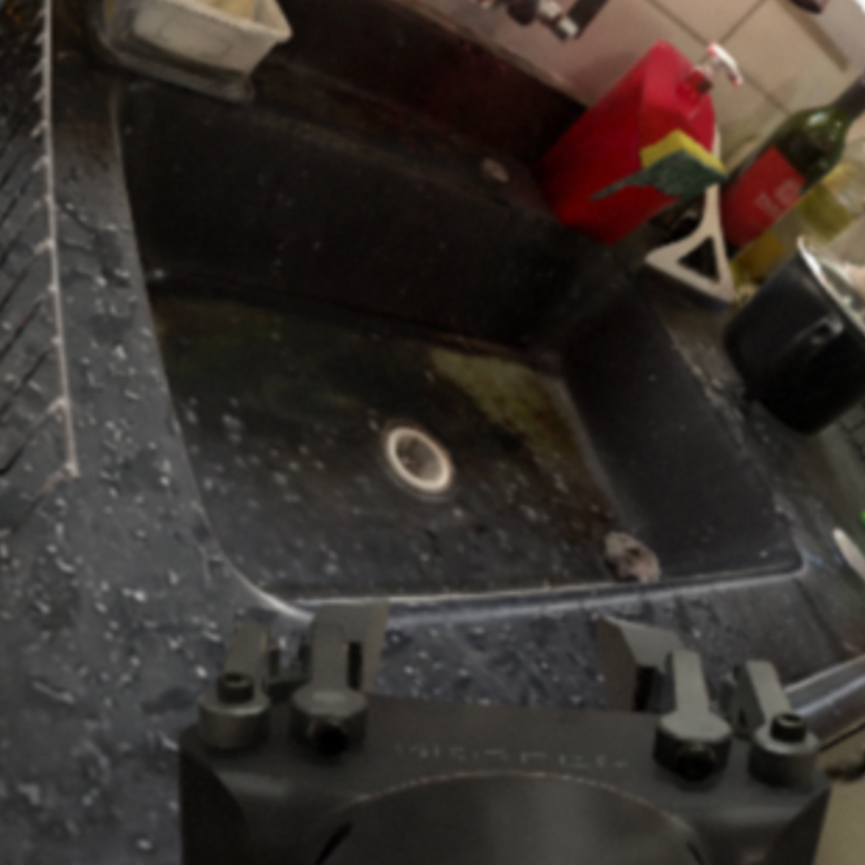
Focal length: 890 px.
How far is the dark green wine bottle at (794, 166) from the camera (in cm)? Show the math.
Actual size ≈ 7.0 cm
Edges: (766, 136), (814, 187)
Size in pixels = sqrt((814 - 766)^2 + (187 - 136)^2) = 70 px
Depth = focal length * actual size / size in pixels = 890 * 7.0 / 70 = 89.0 cm
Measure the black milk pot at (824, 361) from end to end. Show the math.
Actual size ≈ 14.7 cm
Edges: (748, 298), (846, 412)
Size in pixels = sqrt((846 - 748)^2 + (412 - 298)^2) = 150 px
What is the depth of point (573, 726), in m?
0.131
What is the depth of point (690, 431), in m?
0.746
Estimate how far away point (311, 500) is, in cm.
51.5
